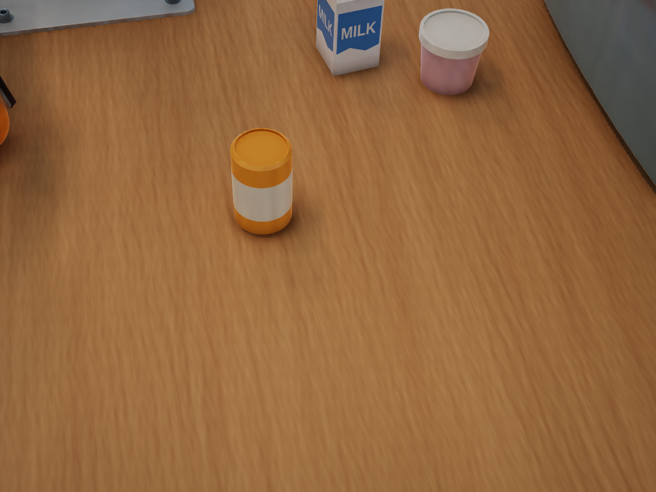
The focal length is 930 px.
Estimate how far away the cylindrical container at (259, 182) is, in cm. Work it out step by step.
Real size: about 7.6 cm
Opposite edges: (260, 128), (263, 234)
Size in pixels = sqrt((263 - 260)^2 + (234 - 128)^2) = 106 px
Depth = focal length * real size / size in pixels = 930 * 7.6 / 106 = 66.7 cm
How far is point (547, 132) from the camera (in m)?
0.745
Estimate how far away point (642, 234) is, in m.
0.677
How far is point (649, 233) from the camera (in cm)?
67.8
